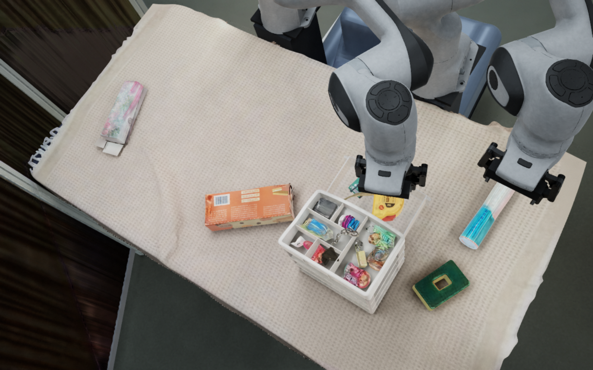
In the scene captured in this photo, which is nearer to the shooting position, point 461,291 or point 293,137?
point 461,291

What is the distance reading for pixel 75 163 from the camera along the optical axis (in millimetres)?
1497

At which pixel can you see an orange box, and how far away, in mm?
(268, 202), 1280 mm

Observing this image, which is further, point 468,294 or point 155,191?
point 155,191

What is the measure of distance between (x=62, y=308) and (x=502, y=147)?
1.40 m

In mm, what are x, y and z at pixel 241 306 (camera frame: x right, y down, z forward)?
(-136, 300, 1248)

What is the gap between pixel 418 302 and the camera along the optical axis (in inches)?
46.33

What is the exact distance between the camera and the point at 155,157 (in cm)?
145.5

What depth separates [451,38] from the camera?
3.822 feet

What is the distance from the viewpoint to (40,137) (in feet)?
5.97

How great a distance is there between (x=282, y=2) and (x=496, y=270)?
765 millimetres

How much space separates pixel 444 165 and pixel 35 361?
129.0 cm

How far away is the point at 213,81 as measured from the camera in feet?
4.98

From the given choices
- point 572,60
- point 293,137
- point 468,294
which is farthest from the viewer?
point 293,137

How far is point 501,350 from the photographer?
110.6 centimetres

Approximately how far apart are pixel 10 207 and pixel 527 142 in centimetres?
131.2

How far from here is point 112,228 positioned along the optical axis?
1.40m

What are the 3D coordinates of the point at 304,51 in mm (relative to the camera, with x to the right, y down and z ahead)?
(26, -431, 1634)

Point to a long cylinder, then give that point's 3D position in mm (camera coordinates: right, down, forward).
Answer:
[478,221], at (421, 84, 1174)
